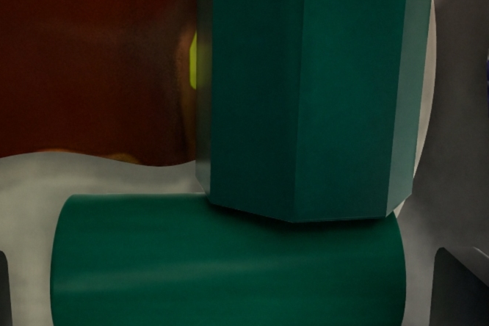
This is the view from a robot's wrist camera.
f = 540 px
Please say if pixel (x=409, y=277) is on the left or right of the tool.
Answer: right
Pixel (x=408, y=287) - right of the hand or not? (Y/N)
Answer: Y
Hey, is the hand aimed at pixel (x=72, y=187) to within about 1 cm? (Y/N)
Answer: N
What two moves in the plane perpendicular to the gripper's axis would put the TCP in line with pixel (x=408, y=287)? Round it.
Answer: right: 5 cm / down: 2 cm
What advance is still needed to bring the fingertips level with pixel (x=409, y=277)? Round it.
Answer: 3 cm
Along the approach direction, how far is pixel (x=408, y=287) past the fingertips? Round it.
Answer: 3 cm
